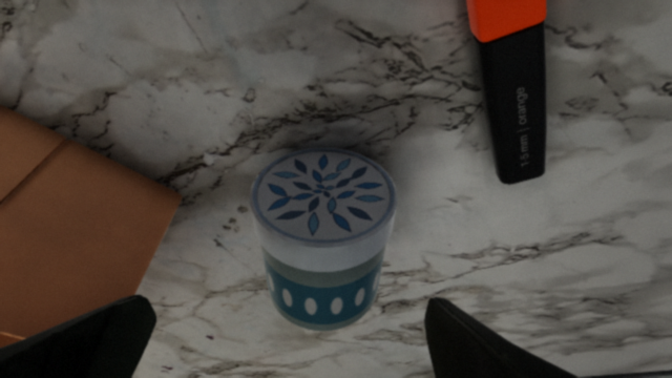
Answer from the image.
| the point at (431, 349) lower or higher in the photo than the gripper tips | lower |
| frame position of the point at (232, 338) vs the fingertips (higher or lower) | lower |
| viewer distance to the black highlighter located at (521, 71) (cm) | 14 |
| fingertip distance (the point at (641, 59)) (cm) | 17 |
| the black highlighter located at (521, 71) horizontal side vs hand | right |
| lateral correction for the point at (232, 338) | left |
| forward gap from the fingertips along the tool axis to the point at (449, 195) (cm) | 9 |
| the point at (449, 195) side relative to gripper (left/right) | right |
